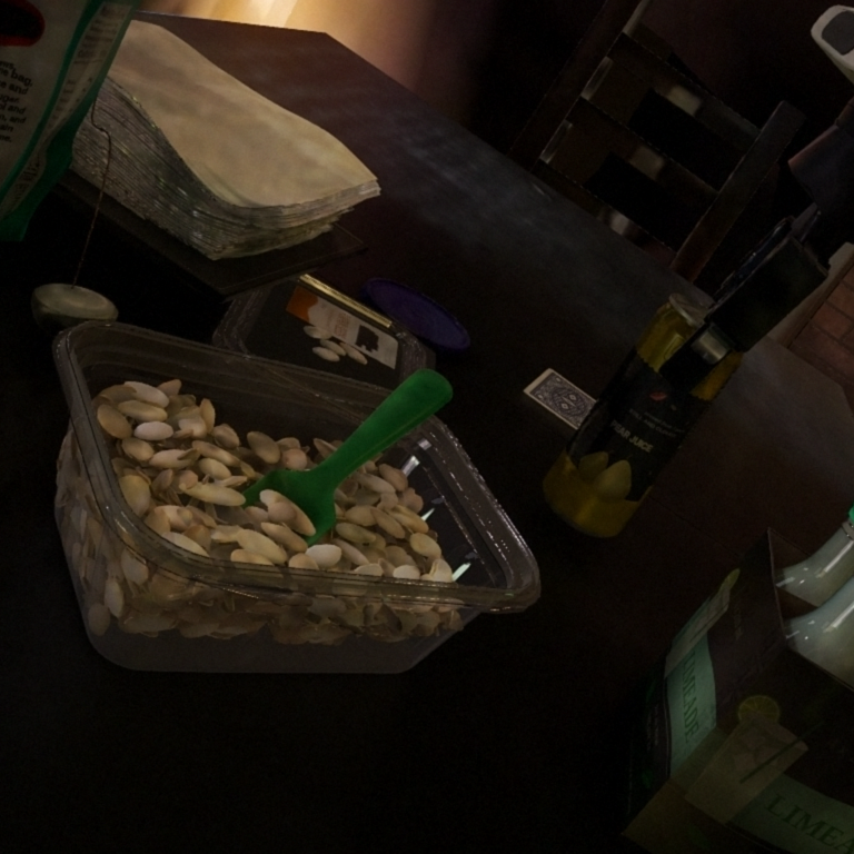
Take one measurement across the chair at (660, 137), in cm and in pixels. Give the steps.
Physical size ≈ 40.2 cm
Edge pixels: (561, 69), (750, 199)
Size in the image = √((750 - 561)² + (199 - 69)²) = 229 px
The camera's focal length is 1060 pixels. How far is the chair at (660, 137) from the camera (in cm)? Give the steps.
Distance from the camera = focal length · physical size / size in the image = 1060 · 40.2 / 229 = 186.1 cm
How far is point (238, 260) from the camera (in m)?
0.604
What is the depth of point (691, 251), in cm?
190.9
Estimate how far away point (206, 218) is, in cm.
57.5
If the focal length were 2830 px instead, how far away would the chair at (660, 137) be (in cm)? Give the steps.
Distance from the camera = focal length · physical size / size in the image = 2830 · 40.2 / 229 = 496.8 cm
